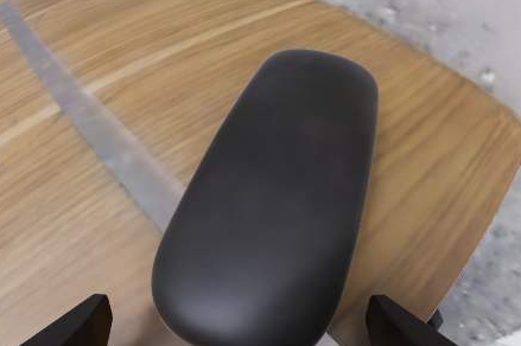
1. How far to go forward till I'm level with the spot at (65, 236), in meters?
0.047 m
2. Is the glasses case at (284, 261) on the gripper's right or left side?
right
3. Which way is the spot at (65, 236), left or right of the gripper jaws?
left
